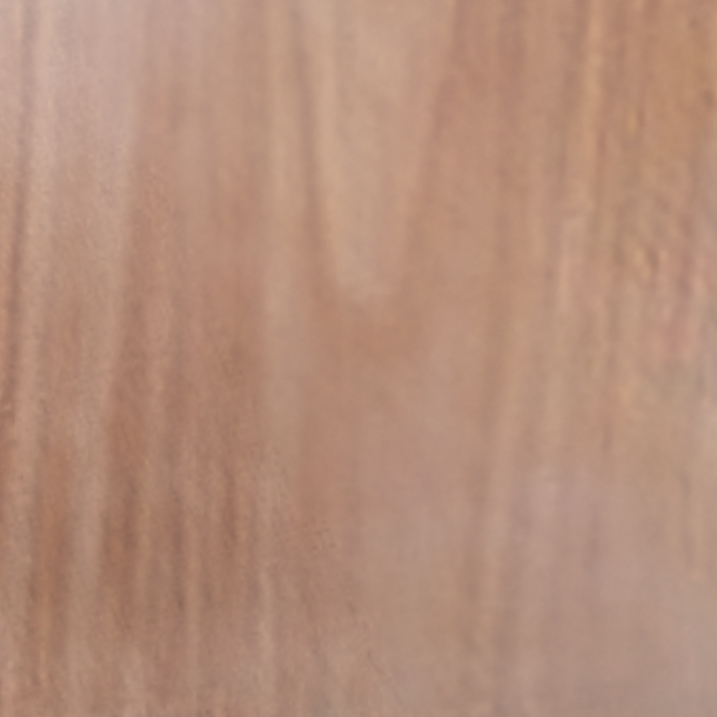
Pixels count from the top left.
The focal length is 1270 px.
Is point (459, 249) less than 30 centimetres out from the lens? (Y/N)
Y
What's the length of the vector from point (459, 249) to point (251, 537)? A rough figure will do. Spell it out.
Six centimetres
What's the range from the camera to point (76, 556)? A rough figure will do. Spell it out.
Twenty-one centimetres
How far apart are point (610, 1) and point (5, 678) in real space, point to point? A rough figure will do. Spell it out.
Fifteen centimetres
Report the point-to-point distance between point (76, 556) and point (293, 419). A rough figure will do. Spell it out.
Four centimetres
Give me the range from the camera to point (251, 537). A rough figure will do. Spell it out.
Twenty-one centimetres
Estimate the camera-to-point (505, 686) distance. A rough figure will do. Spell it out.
Twenty-one centimetres
